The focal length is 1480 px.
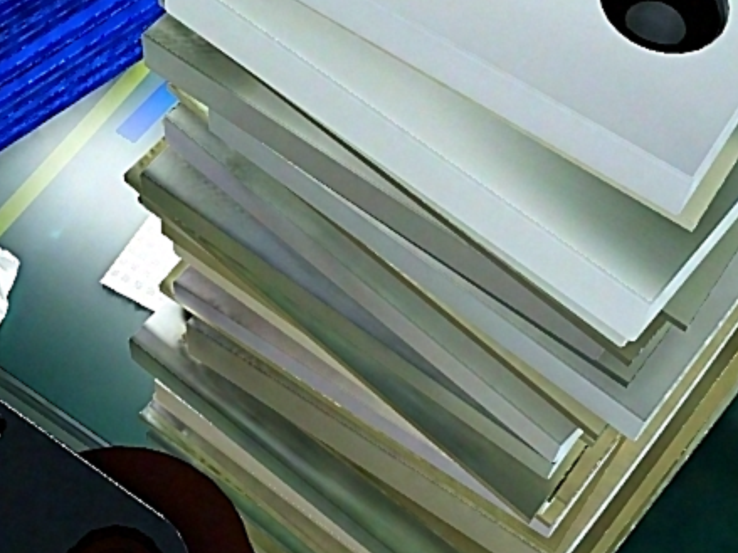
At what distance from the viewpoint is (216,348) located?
2.602ft

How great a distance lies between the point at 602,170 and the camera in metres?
0.54

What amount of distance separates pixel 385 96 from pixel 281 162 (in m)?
0.09

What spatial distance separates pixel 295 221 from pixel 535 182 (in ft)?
0.47

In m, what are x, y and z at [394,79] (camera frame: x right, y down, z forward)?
(0.010, -0.074, 0.562)

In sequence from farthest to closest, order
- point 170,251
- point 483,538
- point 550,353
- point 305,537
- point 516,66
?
point 170,251
point 305,537
point 483,538
point 550,353
point 516,66

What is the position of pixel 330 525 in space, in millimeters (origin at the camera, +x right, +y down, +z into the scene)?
(-22, 142, 851)

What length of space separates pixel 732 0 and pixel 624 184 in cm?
8.5

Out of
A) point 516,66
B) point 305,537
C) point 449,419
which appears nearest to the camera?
point 516,66

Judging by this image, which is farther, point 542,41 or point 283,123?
point 283,123

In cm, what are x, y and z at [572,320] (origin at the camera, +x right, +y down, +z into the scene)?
(7.9, 1.7, 57.2)

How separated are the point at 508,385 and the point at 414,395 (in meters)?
0.06

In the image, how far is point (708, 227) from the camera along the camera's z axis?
21.22 inches

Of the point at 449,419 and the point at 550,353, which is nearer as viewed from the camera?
the point at 550,353

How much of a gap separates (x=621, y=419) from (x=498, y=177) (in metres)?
0.12

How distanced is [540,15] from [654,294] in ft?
0.36

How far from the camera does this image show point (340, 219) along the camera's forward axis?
0.64 meters

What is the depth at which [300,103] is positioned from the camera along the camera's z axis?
1.924ft

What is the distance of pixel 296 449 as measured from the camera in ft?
2.65

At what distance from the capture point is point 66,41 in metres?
1.15

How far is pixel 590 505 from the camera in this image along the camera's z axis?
756 millimetres

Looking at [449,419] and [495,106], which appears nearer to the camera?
[495,106]

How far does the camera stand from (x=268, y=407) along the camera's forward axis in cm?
81.9
